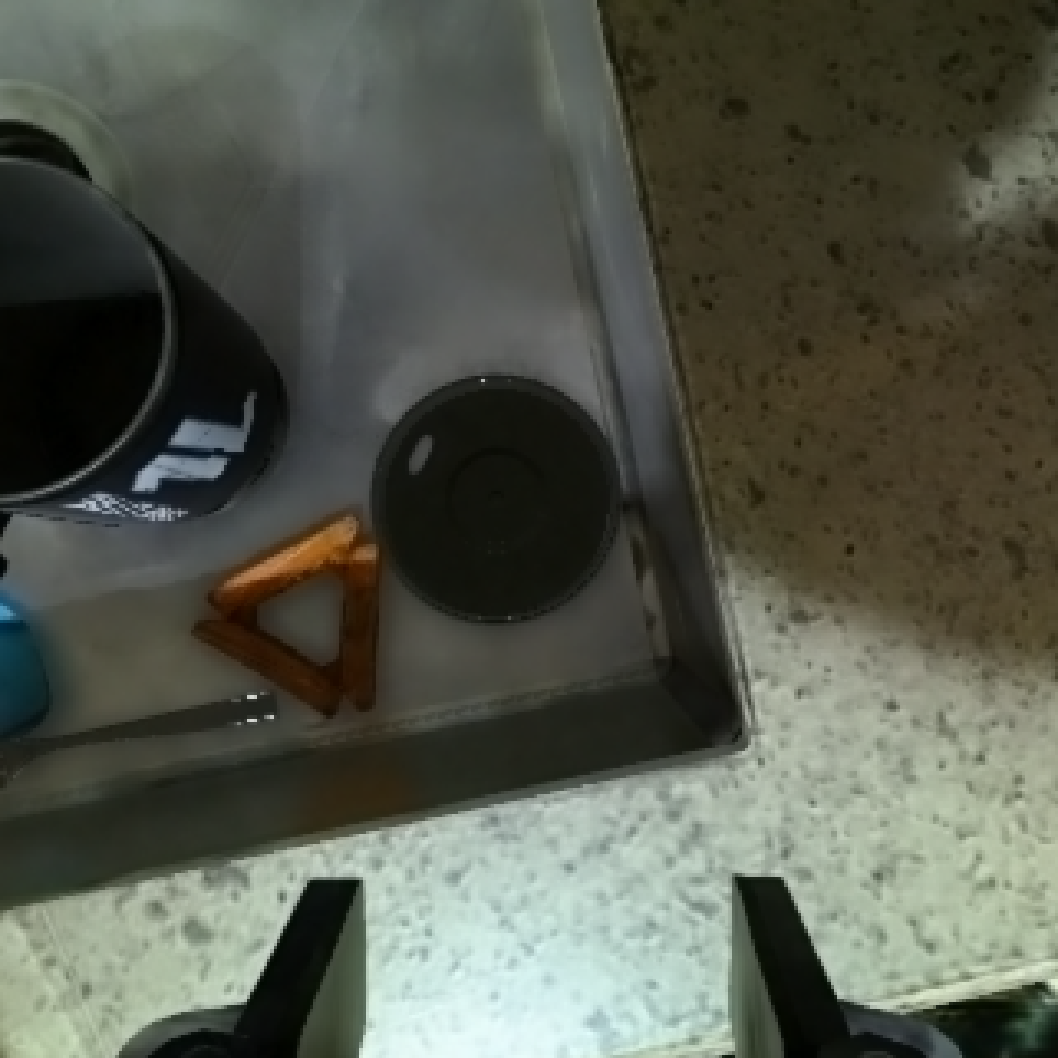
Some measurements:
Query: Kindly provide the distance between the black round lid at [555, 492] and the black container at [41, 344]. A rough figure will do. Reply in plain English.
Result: A straight line from the black round lid at [555, 492] to the black container at [41, 344] would be 22 cm long.
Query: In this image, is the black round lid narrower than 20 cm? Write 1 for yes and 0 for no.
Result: 1
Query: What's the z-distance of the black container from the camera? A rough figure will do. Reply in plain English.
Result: The camera depth at the black container is 43 cm.
